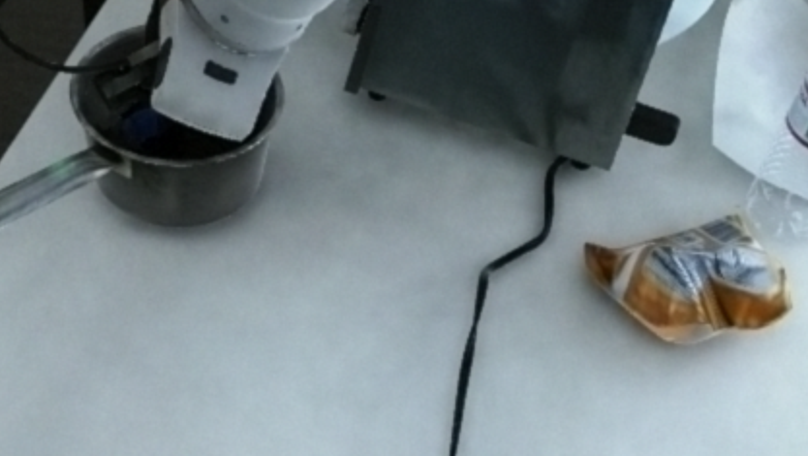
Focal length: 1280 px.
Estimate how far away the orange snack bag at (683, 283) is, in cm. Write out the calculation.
True size ≈ 12.3 cm
Edges: (614, 298), (782, 264)
Apparent size = sqrt((782 - 614)^2 + (298 - 264)^2) = 171 px
Distance = focal length * true size / apparent size = 1280 * 12.3 / 171 = 92.1 cm
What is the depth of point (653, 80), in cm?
112.7
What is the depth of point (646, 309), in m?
0.930
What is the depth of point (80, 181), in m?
0.874
